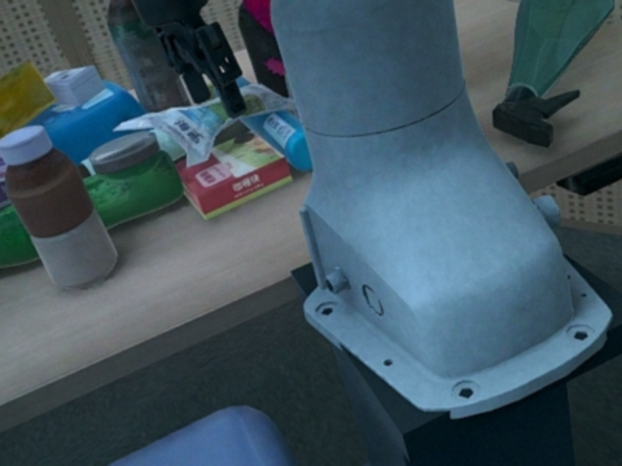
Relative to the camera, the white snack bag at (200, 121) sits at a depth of 0.785 meters.
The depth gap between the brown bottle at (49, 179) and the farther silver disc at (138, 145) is 0.103 meters.
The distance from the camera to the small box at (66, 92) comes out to 0.883 meters.
